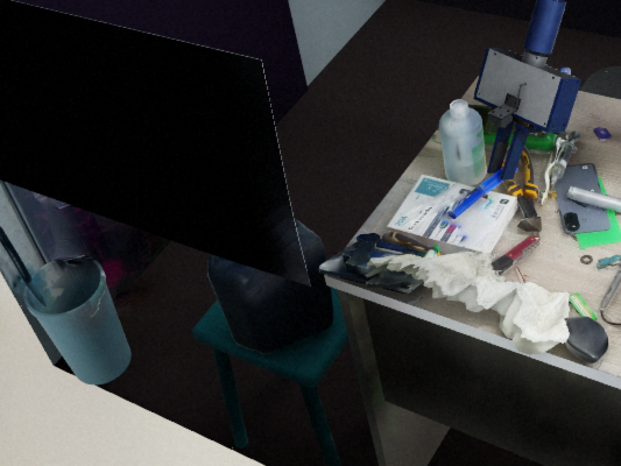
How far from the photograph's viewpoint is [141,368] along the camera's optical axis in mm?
2604

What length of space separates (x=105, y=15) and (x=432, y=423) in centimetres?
120.5

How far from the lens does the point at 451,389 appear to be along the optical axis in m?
1.804

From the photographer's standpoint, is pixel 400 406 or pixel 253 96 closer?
pixel 253 96

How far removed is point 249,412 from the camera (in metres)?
2.448

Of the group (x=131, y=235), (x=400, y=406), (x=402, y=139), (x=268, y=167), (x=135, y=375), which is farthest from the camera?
(x=402, y=139)

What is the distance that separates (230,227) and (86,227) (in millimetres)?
979

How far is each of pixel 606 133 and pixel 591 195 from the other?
0.184 m

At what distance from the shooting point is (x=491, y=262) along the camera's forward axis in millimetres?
1624

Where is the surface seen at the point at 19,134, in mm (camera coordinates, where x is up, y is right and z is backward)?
(181, -534, -1910)

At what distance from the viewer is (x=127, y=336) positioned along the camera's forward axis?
2.691m

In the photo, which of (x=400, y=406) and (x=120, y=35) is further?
(x=400, y=406)

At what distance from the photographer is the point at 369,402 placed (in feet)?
6.294

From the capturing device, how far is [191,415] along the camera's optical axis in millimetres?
2473

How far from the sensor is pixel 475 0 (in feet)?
11.178

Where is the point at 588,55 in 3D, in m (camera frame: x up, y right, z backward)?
(0.541, 0.848, -3.173)

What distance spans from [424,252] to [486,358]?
20.0 centimetres
